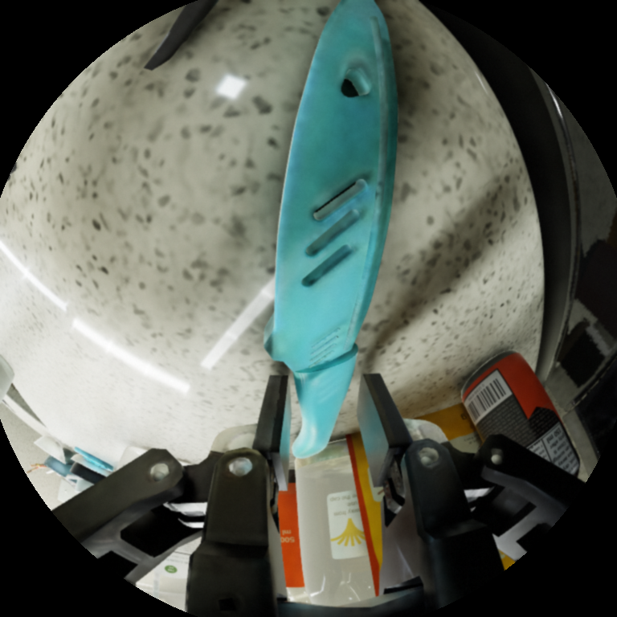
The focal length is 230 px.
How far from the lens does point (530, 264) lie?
0.064 m

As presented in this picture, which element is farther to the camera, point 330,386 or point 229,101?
point 330,386

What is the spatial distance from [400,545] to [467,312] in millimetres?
83

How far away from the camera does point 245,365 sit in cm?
8.1

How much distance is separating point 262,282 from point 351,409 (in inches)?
3.42

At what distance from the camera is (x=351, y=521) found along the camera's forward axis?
0.296ft

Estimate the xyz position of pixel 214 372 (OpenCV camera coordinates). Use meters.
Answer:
(-0.037, 0.025, 0.082)

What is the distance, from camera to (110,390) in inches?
3.53

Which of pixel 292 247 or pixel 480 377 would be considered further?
pixel 480 377

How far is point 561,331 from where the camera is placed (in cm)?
7.4

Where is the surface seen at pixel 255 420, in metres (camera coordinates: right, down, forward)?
(-0.029, 0.061, 0.110)

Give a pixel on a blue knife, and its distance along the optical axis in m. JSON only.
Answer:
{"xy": [308, 327], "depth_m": 0.060}

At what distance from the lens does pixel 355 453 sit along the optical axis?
0.403ft

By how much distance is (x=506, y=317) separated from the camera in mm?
82

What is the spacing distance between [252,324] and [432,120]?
77mm

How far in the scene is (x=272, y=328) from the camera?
0.199 ft

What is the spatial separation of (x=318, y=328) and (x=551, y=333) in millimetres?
184

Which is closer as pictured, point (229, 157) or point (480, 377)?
point (229, 157)
